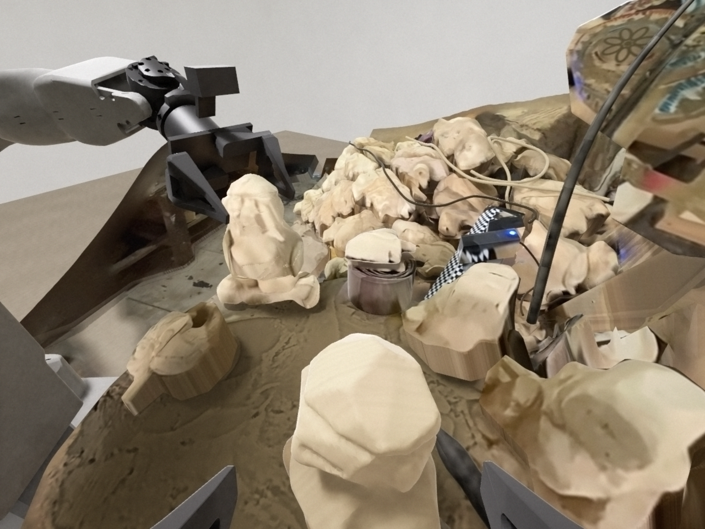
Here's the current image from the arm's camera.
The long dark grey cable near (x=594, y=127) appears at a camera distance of 23.1 centimeters.
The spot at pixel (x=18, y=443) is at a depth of 41.5 centimeters.
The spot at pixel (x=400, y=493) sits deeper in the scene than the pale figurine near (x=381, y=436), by 2.7 centimeters.
